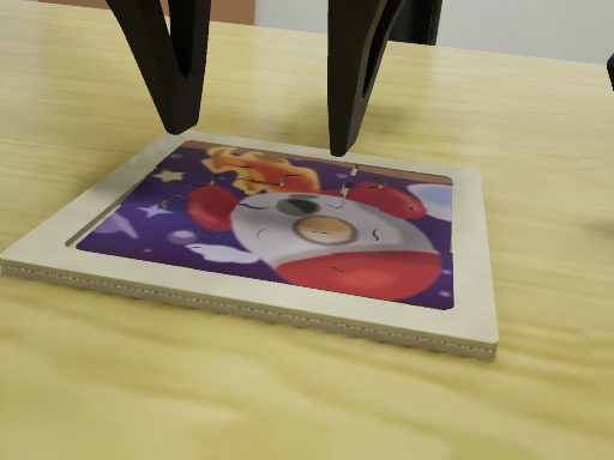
larger camera distance the wooden rocket puzzle board near (x=139, y=277) or the surface at (x=366, y=100): The surface at (x=366, y=100).
the surface at (x=77, y=244) depth from viewpoint: 163 mm.
the wooden rocket puzzle board near (x=139, y=277) / the surface at (x=286, y=262) distance: 34 mm.
the surface at (x=76, y=8) camera depth: 515 mm.
